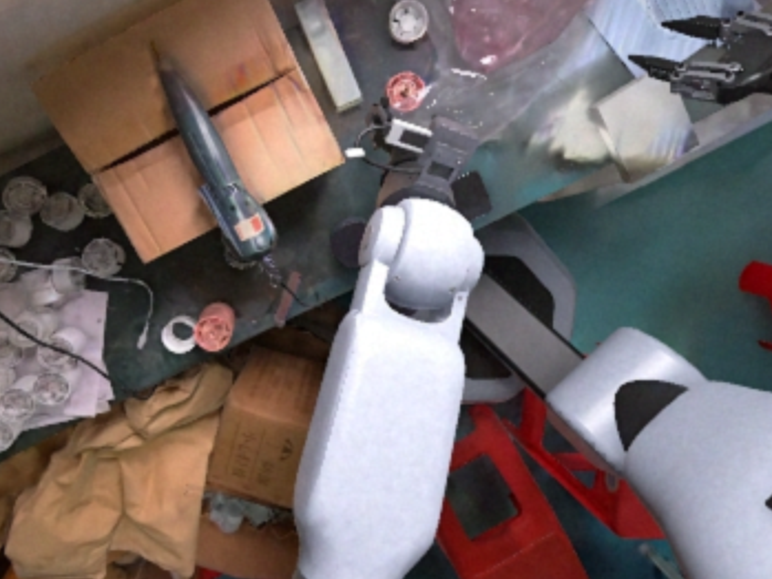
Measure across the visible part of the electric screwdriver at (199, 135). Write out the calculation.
Actual size ≈ 29.8 cm
Opposite edges: (151, 39), (274, 286)
Apparent size = √((274 - 151)² + (286 - 39)²) = 276 px
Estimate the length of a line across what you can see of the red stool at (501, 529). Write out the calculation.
Actual size ≈ 29.7 cm
Opposite edges: (449, 560), (548, 502)
Apparent size = √((548 - 449)² + (560 - 502)²) = 115 px
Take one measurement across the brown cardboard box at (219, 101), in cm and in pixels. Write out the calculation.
Actual size ≈ 26.7 cm
Opposite edges: (84, 170), (298, 61)
Apparent size = √((298 - 84)² + (170 - 61)²) = 240 px
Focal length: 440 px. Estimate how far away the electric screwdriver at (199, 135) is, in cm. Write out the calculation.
Depth = focal length × actual size / apparent size = 440 × 29.8 / 276 = 47.5 cm
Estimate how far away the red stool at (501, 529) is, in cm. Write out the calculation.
Depth = focal length × actual size / apparent size = 440 × 29.7 / 115 = 113.6 cm
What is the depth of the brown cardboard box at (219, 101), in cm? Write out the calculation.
Depth = focal length × actual size / apparent size = 440 × 26.7 / 240 = 49.0 cm
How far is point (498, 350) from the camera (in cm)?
99.2
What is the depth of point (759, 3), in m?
0.670
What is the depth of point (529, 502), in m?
1.156
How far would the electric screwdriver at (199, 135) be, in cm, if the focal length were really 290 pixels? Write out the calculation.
Depth = focal length × actual size / apparent size = 290 × 29.8 / 276 = 31.3 cm
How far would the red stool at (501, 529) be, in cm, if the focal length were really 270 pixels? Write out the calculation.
Depth = focal length × actual size / apparent size = 270 × 29.7 / 115 = 69.7 cm
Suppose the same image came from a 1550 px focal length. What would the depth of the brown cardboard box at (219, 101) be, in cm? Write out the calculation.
Depth = focal length × actual size / apparent size = 1550 × 26.7 / 240 = 172.4 cm
